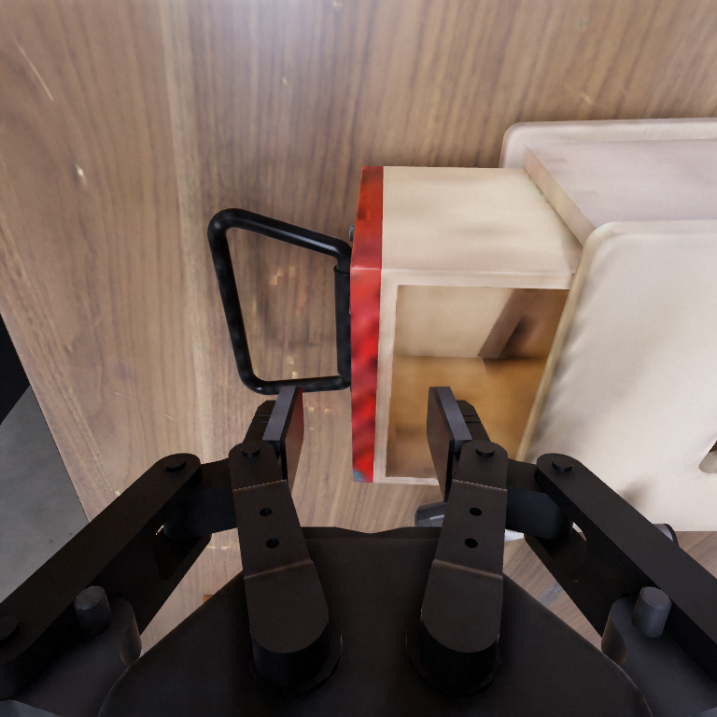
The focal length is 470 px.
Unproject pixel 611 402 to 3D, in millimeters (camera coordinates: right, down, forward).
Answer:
(86, 15, 160)

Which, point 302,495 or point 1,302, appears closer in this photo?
point 1,302

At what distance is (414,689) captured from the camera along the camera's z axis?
7.1cm

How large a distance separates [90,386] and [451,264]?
270 millimetres

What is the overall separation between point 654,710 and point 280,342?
0.794 ft

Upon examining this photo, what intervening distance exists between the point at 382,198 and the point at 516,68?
7.9 centimetres

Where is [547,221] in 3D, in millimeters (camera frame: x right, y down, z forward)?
(67, -49, 168)

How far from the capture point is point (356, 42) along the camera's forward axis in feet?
0.611

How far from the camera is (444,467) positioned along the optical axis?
0.140 metres

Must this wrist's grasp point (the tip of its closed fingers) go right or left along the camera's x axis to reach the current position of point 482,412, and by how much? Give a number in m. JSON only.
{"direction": "right", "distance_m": 0.061}

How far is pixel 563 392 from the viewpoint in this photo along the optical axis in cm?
15.7

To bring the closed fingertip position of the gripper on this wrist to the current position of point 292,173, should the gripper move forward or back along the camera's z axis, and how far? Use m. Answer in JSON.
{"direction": "forward", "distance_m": 0.053}

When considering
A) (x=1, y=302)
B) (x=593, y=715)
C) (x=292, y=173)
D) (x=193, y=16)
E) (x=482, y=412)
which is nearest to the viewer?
(x=593, y=715)

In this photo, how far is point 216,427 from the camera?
34.0cm

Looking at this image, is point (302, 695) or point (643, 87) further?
point (643, 87)

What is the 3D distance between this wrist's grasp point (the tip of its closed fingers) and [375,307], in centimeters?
3.9

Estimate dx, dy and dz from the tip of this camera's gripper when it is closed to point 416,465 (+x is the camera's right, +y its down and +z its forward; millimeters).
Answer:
(24, 29, 52)

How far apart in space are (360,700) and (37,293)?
0.279 metres

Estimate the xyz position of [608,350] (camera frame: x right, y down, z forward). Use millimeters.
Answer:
(77, -2, 145)

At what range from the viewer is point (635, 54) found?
189 mm

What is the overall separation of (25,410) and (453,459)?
135.5cm

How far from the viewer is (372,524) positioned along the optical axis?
0.428m

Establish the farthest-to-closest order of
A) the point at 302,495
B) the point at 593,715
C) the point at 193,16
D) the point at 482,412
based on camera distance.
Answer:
the point at 302,495 > the point at 482,412 > the point at 193,16 > the point at 593,715

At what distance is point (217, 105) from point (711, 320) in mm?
200

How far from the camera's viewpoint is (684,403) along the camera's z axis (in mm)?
160

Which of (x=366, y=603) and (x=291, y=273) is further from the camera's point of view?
(x=291, y=273)

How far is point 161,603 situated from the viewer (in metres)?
0.110
